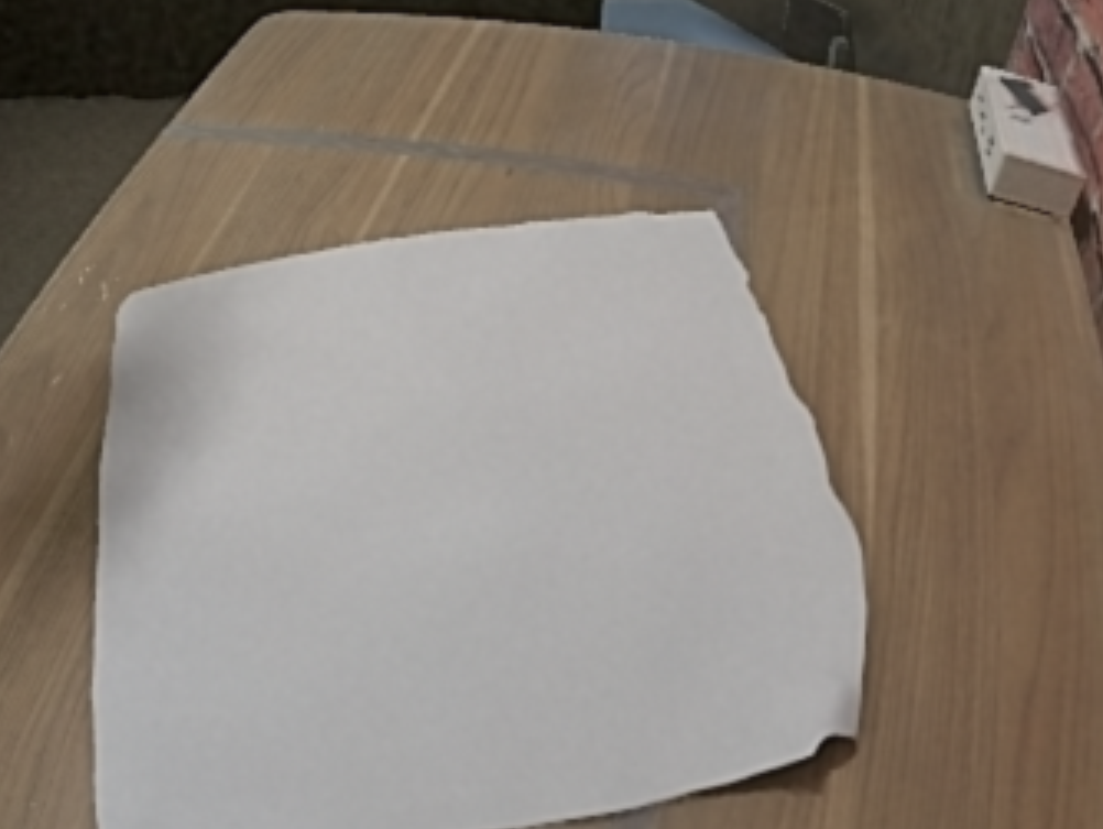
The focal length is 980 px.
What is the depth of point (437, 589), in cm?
48.9
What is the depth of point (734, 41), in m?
1.660
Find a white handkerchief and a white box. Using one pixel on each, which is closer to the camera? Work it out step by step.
White handkerchief: at (404, 573), depth ≈ 49.7 cm
White box: at (1028, 113), depth ≈ 62.4 cm
Compare the depths: 49.7 < 62.4
Answer: white handkerchief
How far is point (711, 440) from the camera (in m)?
0.530
